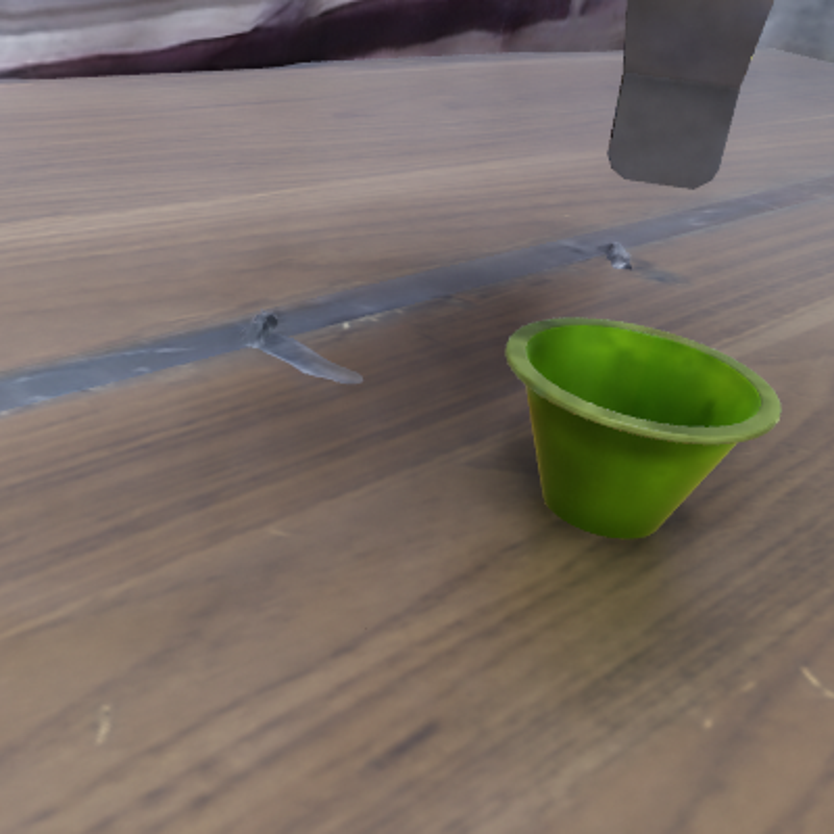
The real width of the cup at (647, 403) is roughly 2.0 inches.
